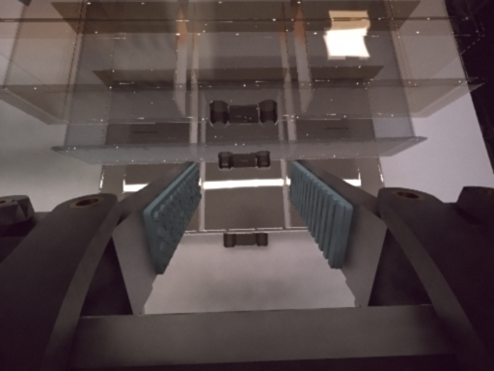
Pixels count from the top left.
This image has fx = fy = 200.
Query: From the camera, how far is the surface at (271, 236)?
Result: approximately 17 cm
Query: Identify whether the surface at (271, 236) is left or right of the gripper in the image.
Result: right
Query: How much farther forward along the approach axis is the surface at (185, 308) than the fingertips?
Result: approximately 1 cm
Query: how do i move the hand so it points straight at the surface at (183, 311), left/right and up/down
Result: left 5 cm; down 11 cm
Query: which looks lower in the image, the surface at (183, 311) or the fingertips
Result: the surface at (183, 311)
